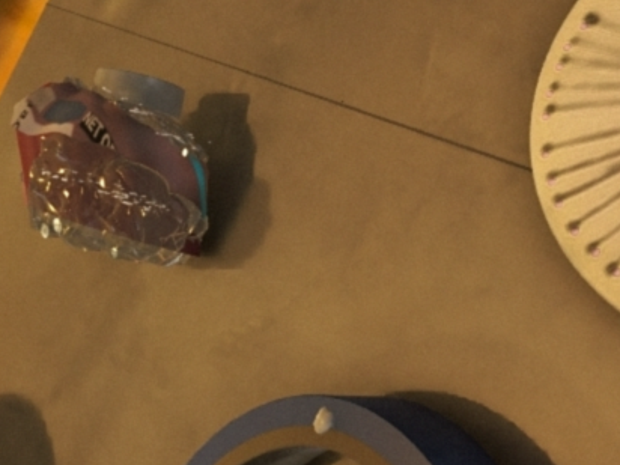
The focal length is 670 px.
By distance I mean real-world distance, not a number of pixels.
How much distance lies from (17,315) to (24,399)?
3.9cm

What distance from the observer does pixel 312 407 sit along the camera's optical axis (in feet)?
0.48

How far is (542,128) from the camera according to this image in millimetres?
144

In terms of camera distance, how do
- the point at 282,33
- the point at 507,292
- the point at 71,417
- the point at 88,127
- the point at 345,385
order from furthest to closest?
the point at 71,417
the point at 282,33
the point at 88,127
the point at 345,385
the point at 507,292

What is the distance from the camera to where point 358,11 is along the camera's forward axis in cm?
20.7

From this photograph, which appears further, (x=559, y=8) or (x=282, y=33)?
(x=282, y=33)

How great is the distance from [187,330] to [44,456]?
78mm

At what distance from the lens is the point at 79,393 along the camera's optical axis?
0.25 meters

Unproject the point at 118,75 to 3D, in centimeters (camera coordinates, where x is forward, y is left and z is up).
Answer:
(21.5, 5.8, 4.9)

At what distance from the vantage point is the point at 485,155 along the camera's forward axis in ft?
0.53

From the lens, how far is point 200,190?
219 millimetres

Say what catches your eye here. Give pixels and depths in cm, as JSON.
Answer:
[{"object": "crumpled clear plastic packaging", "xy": [101, 142], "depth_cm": 20.2}]

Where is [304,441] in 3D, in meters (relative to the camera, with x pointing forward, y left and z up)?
(0.144, 0.000, -0.044)

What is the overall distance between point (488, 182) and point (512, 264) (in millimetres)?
22

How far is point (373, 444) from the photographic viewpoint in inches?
5.17

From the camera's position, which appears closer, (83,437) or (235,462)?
(235,462)

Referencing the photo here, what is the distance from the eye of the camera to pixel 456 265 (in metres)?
0.16

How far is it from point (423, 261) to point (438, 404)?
0.04 meters
